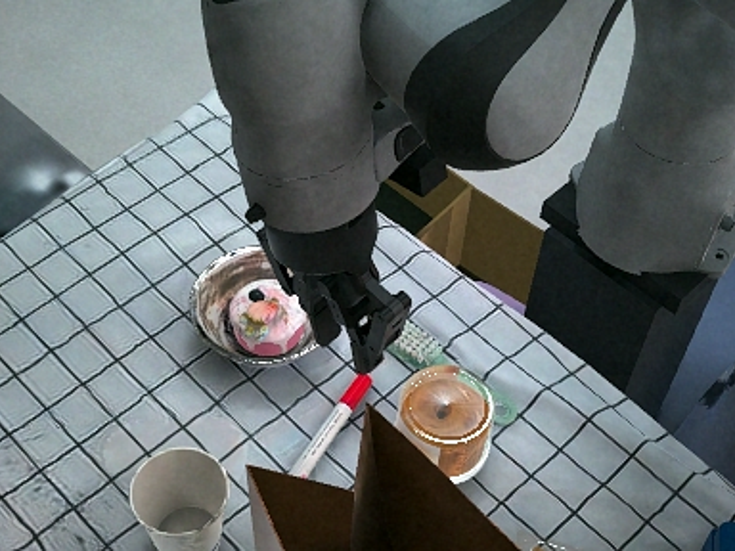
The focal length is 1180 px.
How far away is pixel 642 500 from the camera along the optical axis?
100.3 centimetres

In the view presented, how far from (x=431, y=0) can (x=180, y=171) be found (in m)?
0.625

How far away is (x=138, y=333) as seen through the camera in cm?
109.1

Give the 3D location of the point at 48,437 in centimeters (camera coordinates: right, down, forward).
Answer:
(-27.6, 14.0, 102.0)

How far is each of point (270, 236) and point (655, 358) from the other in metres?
0.628

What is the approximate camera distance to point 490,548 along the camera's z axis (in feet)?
2.358

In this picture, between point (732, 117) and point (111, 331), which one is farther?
point (111, 331)

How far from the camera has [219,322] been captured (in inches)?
42.98

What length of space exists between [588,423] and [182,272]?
409mm

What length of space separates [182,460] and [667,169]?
0.491 meters

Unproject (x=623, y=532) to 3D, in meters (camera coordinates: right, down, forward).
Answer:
(0.214, 0.216, 0.985)

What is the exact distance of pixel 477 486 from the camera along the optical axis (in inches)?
39.65

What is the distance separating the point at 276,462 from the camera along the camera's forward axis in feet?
3.324

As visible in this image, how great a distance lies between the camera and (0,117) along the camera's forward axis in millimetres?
1583

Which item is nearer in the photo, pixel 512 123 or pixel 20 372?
pixel 512 123

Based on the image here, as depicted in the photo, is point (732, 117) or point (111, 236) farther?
point (111, 236)

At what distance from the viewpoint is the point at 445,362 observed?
42.47 inches
